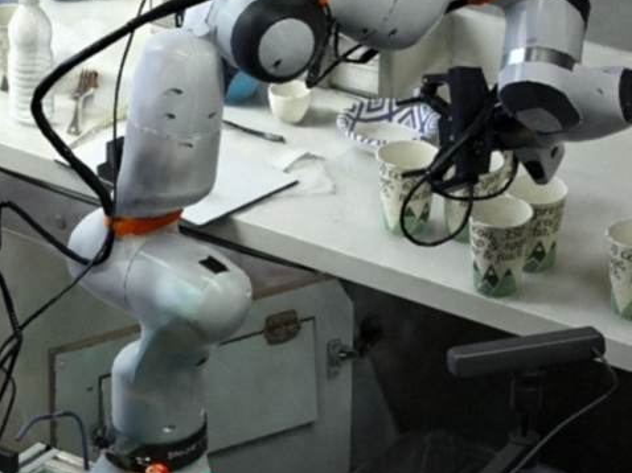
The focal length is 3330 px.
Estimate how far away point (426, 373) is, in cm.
485.1
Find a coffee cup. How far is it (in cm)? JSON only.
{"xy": [499, 218], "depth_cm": 443.3}
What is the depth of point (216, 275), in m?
3.806
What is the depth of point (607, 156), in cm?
479.6
